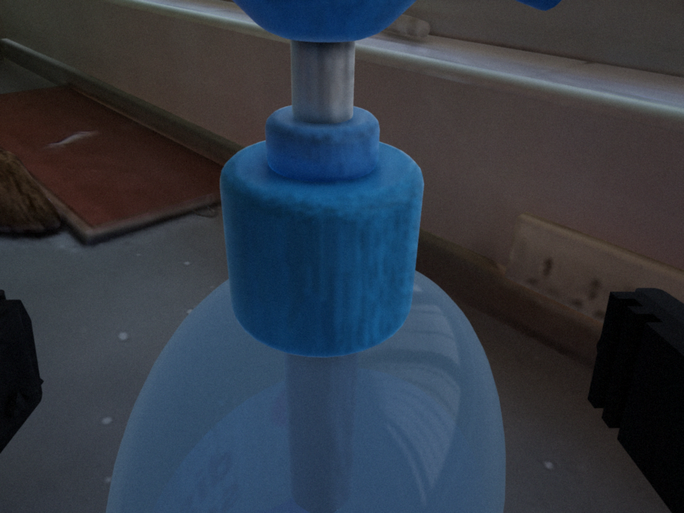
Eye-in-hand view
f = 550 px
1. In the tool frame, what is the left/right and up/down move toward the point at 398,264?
right: 1.2 cm; up: 0.2 cm
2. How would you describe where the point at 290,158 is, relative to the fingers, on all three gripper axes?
left: 0.5 cm; up: 2.0 cm; forward: 2.4 cm
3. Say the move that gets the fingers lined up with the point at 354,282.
right: 0.5 cm; up: 0.1 cm
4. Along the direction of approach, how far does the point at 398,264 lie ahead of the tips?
approximately 2.2 cm
